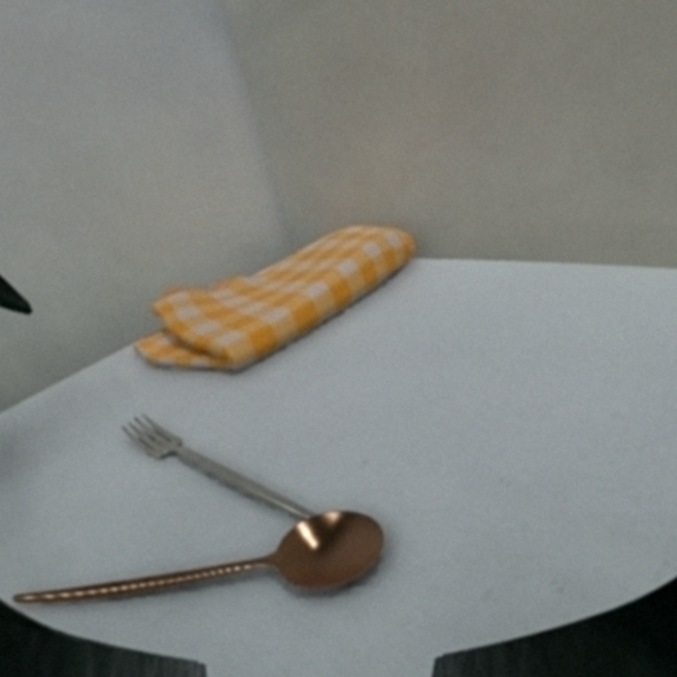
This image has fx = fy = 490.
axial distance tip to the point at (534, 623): 68 millimetres
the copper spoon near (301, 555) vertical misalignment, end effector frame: 53 millimetres down
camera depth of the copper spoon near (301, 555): 214 millimetres
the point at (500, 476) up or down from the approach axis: down
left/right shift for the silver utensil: 30 millimetres to the left
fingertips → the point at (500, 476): 182 millimetres
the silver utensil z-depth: 272 millimetres
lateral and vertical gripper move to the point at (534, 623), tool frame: 86 millimetres to the right and 54 millimetres down
